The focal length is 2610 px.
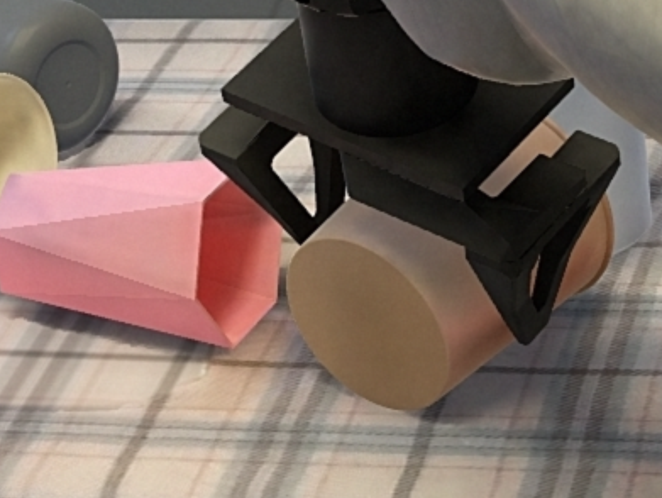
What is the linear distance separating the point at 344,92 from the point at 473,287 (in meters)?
0.093

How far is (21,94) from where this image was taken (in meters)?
1.093

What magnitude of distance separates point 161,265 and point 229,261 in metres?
0.060

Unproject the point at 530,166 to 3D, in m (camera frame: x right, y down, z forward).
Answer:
(0.067, -0.028, 0.883)

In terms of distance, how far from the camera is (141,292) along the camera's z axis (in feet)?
3.213

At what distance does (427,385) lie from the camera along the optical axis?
923 mm

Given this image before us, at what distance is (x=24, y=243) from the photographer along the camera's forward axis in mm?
1005

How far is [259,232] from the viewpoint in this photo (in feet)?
3.357

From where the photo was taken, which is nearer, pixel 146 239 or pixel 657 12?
pixel 657 12

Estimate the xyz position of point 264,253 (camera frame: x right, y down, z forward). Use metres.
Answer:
(-0.026, 0.002, 1.022)

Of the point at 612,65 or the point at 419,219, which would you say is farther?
the point at 419,219

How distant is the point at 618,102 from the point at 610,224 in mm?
351

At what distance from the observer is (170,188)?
0.981 metres

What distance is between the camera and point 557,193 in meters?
0.871

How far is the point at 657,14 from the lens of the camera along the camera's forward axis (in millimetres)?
565

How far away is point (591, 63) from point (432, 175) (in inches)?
9.78

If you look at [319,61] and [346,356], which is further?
[346,356]

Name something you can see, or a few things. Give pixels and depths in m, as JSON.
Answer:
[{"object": "pink faceted cup", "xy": [156, 254], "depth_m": 0.974}]
